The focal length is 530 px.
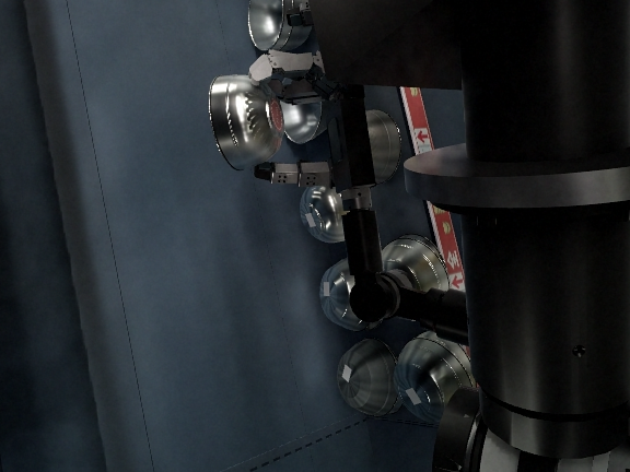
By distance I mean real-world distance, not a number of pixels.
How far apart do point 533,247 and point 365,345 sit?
81.0 centimetres

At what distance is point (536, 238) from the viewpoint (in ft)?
0.900

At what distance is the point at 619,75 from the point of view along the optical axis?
0.258 m

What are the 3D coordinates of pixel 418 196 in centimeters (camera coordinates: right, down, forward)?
(5.8, -2.2, 29.3)

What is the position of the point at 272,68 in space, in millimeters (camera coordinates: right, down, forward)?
(-56, -224, 702)

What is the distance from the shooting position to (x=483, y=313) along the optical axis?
0.313 metres

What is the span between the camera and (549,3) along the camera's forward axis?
0.810 feet

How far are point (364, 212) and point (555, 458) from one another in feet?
1.487

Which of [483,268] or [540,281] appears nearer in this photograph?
[540,281]

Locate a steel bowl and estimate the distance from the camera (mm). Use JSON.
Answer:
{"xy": [245, 134], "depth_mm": 728}

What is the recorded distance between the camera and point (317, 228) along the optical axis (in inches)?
40.94

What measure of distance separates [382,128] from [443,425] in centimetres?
65.0

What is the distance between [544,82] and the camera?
257 millimetres

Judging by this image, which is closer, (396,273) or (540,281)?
(540,281)

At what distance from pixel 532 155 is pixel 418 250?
0.634 metres

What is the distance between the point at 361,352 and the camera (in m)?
1.040

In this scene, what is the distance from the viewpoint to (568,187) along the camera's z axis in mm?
232

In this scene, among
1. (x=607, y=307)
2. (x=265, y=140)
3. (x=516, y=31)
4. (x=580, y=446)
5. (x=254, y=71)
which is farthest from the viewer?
(x=265, y=140)
